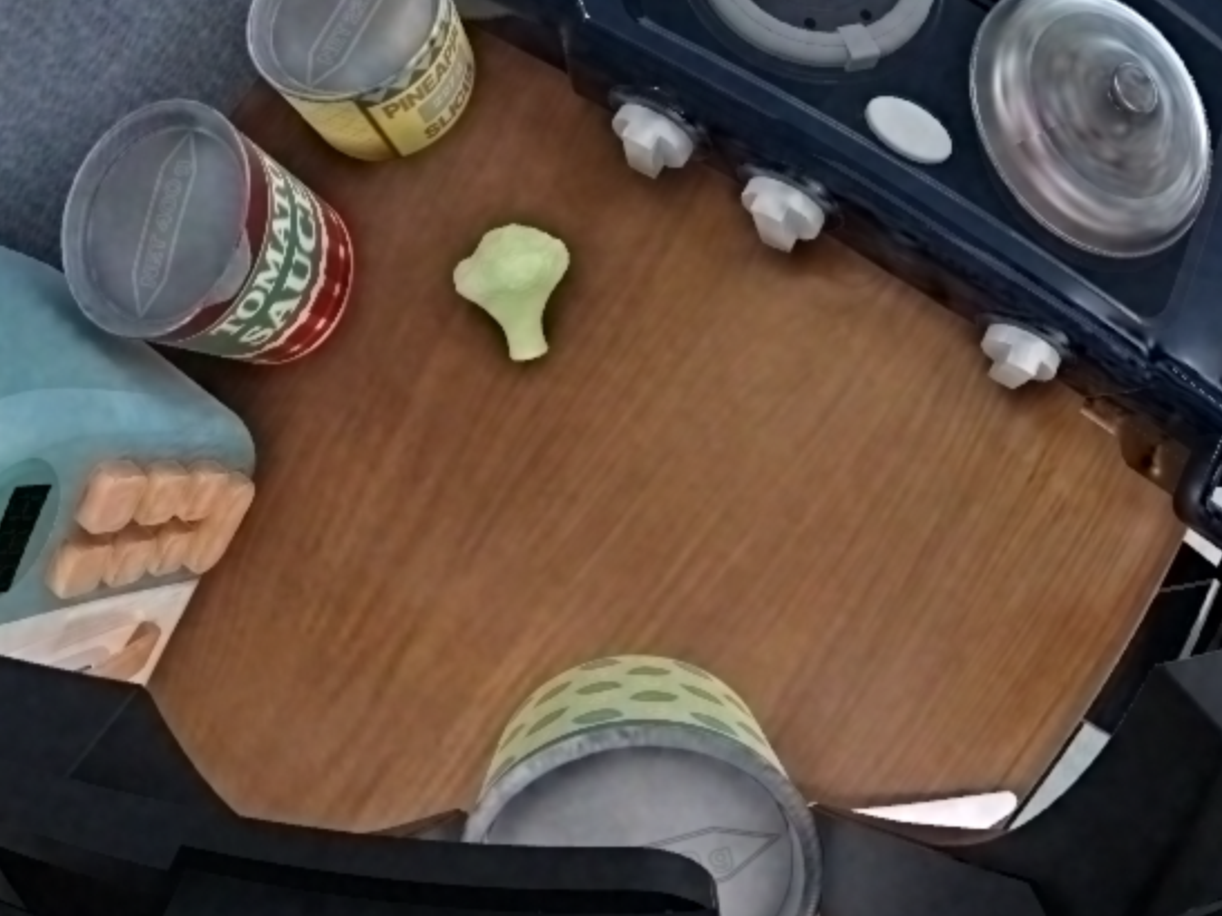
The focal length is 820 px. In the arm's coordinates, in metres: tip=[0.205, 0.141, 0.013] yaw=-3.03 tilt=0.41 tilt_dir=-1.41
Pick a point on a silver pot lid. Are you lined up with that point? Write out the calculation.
Silver pot lid: at (1093, 141)
Going straight down, the gripper lands at: (633, 769)
Gap right in the image ≈ 0.137 m
Gap up in the image ≈ 0.160 m
Image right, in the arm's axes = (cos(yaw), sin(yaw)) = (cos(-3.03), sin(-3.03)) = (-0.994, -0.111)
Image up, in the arm's axes = (-sin(yaw), cos(yaw)) = (0.111, -0.994)
Move = gap right · image right + gap up · image up = 0.137 · (-0.994, -0.111) + 0.160 · (0.111, -0.994) = (-0.118, -0.174) m
Target = tip + move = (0.205, 0.141) + (-0.118, -0.174) = (0.087, -0.033) m
Length of the move = √((-0.118)² + (-0.174)²) = 0.210 m
Lined up (within 0.02 m)? 0.210 ≥ 0.02, so no
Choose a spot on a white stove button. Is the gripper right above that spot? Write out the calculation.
White stove button: at (883, 117)
Going straight down, the gripper lands at: (633, 769)
Gap right in the image ≈ 0.077 m
Gap up in the image ≈ 0.173 m
Image right, in the arm's axes = (cos(yaw), sin(yaw)) = (cos(-3.03), sin(-3.03)) = (-0.994, -0.111)
Image up, in the arm's axes = (-sin(yaw), cos(yaw)) = (0.111, -0.994)
Move = gap right · image right + gap up · image up = 0.077 · (-0.994, -0.111) + 0.173 · (0.111, -0.994) = (-0.057, -0.181) m
Target = tip + move = (0.205, 0.141) + (-0.057, -0.181) = (0.148, -0.040) m
Length of the move = √((-0.057)² + (-0.181)²) = 0.190 m
Lined up (within 0.02 m)? 0.190 ≥ 0.02, so no
